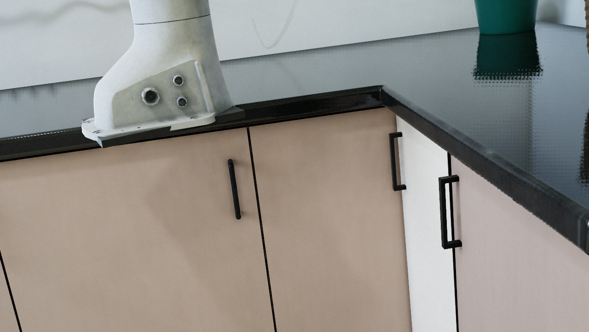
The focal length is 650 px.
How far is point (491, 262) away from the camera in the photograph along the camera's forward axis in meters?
0.808

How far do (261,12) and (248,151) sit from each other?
1.948 ft

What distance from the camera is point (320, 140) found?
1140mm

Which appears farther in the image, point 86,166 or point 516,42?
point 516,42

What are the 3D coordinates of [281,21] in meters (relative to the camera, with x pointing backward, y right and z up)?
(-1.619, -0.031, 0.357)

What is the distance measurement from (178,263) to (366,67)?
1.715 feet

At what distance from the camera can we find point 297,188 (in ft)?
3.805

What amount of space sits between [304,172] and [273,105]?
0.140m

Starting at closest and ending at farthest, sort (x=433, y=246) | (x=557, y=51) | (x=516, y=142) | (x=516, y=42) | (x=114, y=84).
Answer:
1. (x=516, y=142)
2. (x=114, y=84)
3. (x=433, y=246)
4. (x=557, y=51)
5. (x=516, y=42)

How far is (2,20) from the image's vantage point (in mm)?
1528

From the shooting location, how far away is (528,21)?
150.5 centimetres

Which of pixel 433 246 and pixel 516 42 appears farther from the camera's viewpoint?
pixel 516 42

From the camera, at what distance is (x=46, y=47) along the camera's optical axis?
1.559 m

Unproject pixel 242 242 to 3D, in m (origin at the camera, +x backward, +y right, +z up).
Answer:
(-1.174, -0.094, -0.137)

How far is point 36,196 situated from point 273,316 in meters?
0.474

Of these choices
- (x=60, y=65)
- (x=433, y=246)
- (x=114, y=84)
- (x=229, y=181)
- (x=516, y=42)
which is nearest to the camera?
(x=114, y=84)

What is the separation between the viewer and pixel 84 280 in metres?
1.153

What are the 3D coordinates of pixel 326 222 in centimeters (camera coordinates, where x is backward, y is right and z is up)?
(-118.6, 5.9, -10.3)

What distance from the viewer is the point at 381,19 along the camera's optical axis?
1.652 m

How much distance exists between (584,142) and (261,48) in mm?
1048

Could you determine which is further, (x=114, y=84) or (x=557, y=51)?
(x=557, y=51)

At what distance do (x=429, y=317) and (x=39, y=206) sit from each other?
0.695 meters

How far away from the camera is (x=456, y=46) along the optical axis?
142.1 centimetres
